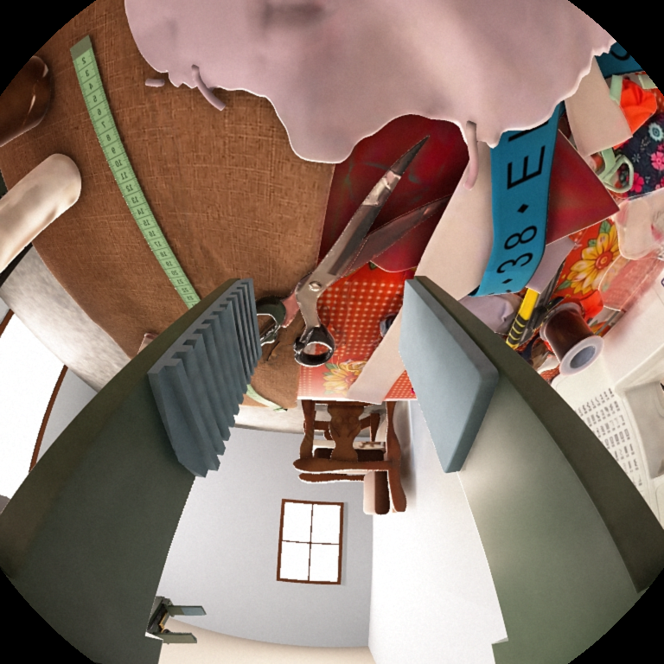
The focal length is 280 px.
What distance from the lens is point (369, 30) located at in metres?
0.060

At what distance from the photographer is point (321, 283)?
0.194 metres

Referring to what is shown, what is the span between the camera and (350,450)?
1.679 metres

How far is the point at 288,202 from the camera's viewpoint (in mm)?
149

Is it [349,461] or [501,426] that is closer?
[501,426]

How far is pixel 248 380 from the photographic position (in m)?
0.070

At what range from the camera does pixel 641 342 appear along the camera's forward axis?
174 mm

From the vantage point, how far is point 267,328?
0.253 meters

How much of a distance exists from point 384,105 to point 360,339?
8.80 inches

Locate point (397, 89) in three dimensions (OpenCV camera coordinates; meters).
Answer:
(0.028, -0.106, 0.088)

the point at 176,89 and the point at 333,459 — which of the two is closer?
the point at 176,89

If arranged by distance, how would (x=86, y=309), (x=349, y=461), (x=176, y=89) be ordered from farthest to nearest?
(x=349, y=461) > (x=86, y=309) > (x=176, y=89)

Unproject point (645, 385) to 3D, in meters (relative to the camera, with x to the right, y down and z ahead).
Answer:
(0.428, 0.073, 0.204)

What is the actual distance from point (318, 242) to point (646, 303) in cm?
35.6

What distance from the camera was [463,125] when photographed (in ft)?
0.277

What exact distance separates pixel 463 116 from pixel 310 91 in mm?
63

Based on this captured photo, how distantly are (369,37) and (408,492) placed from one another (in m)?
2.054

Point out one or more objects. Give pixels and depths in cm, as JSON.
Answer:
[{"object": "green tape measure", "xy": [162, 256], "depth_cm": 18.5}, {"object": "brown thread spool", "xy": [571, 336], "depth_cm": 20.6}]
